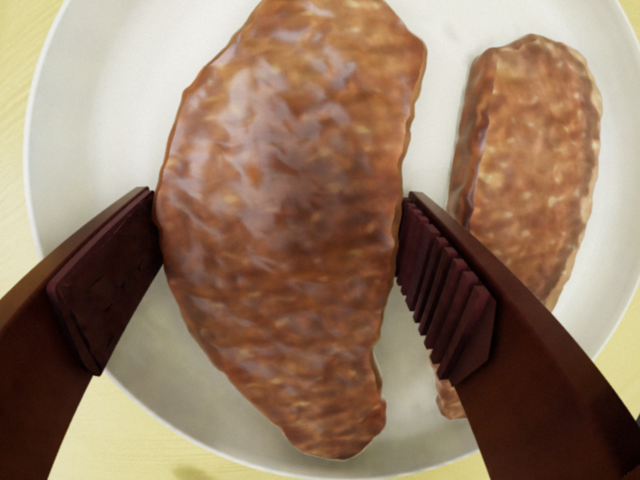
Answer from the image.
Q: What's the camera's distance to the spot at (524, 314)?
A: 0.036 metres
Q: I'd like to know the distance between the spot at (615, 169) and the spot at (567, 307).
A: 0.063 metres
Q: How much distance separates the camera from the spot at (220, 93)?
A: 0.064 metres
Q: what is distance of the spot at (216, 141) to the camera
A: 0.067 metres
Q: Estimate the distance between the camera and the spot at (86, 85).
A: 0.062 metres
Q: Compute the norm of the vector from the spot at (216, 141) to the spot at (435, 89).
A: 0.067 metres
